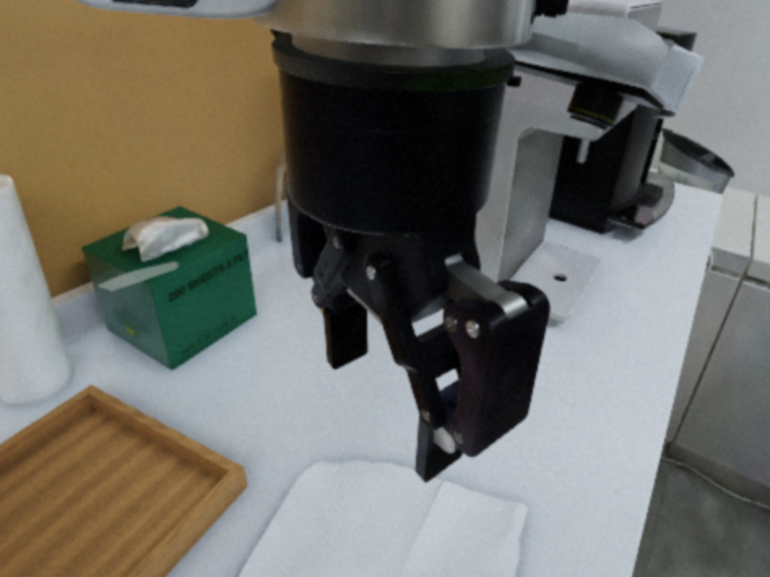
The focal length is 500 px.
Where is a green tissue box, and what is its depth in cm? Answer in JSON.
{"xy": [195, 308], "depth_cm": 53.3}
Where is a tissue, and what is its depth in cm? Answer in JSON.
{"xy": [147, 233], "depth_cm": 49.9}
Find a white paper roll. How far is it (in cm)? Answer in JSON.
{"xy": [30, 330], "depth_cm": 45.3}
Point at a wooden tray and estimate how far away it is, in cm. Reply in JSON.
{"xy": [171, 546], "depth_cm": 35.7}
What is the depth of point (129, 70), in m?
0.541
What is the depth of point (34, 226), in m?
0.508
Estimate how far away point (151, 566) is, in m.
0.344
